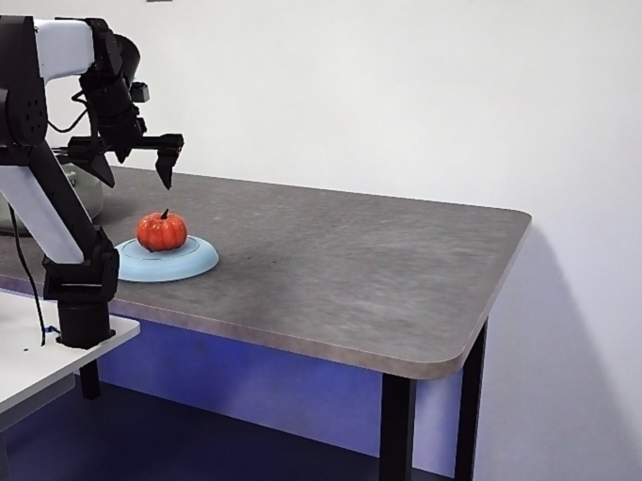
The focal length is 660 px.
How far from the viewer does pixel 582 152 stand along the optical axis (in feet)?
4.532

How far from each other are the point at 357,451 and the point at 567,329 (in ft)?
2.291

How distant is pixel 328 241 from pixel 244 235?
0.167 metres

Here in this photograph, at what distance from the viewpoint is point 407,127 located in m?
1.522

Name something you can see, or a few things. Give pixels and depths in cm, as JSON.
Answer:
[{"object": "orange pumpkin", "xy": [162, 232], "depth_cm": 108.6}]

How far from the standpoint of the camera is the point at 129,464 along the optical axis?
179.3cm

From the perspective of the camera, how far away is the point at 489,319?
1.572 metres

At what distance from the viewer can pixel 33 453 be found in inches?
72.39

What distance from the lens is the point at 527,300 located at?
152.0cm

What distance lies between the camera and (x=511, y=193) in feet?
4.809

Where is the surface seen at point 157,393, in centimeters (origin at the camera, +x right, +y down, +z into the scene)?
(-53.0, 49.8, 211.9)

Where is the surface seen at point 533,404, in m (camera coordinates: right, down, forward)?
(0.515, 0.397, 1.588)

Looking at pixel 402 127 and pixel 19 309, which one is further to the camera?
pixel 402 127

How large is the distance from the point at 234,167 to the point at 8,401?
43.86 inches

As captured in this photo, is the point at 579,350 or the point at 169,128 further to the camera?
the point at 169,128

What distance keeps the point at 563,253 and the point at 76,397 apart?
155.9 cm

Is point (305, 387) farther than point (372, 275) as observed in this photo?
Yes

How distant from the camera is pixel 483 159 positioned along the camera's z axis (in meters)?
1.470
